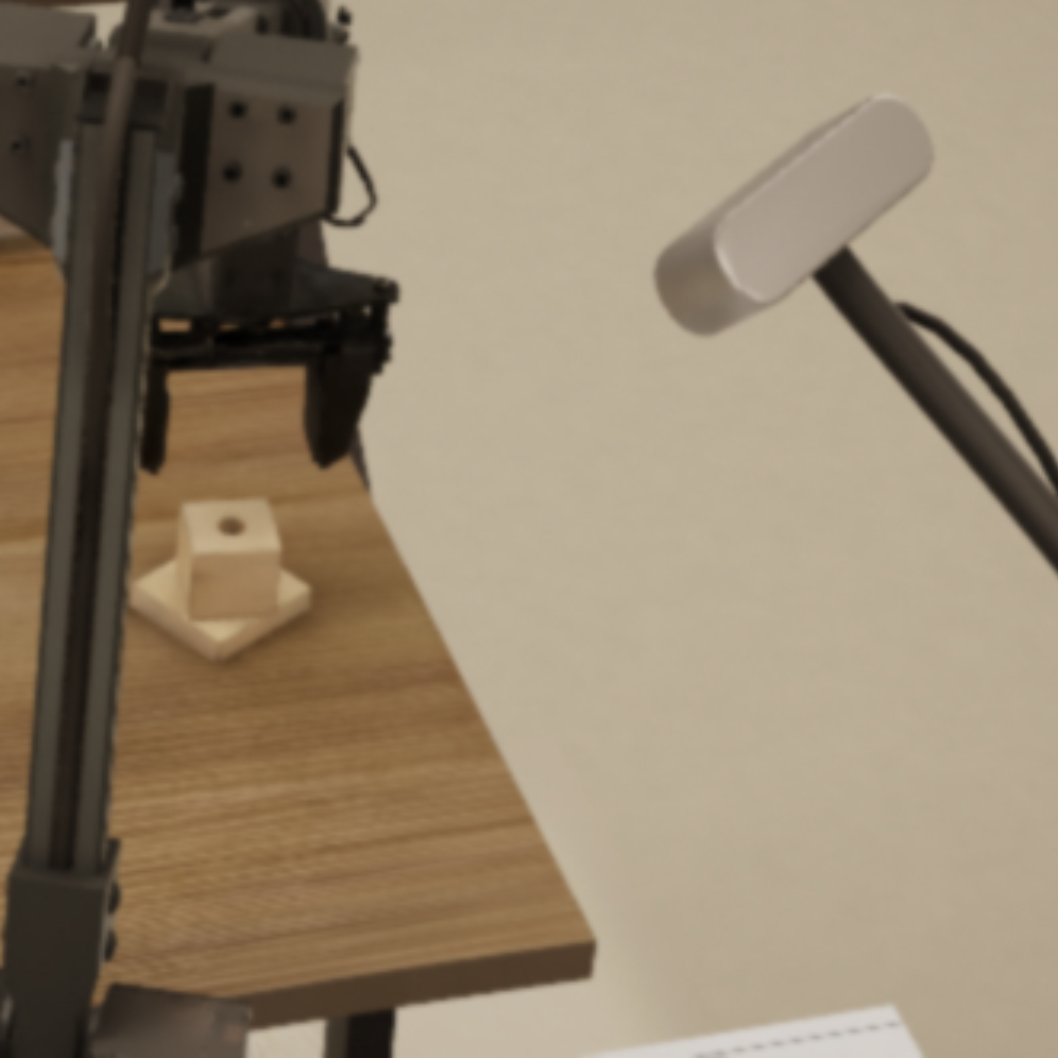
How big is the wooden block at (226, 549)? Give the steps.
Real span ~ 4.0 cm
Edge pixels: (224, 500), (231, 617)
Span in the image = sqrt((231 - 224)**2 + (617 - 500)**2) = 117 px
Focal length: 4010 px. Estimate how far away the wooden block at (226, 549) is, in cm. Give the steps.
Depth = focal length * real span / span in the image = 4010 * 4.0 / 117 = 137.1 cm
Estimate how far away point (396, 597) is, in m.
1.41
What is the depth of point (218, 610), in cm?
136.9
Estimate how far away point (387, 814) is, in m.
1.31
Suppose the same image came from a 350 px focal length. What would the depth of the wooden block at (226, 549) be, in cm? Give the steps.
Depth = focal length * real span / span in the image = 350 * 4.0 / 117 = 12.0 cm
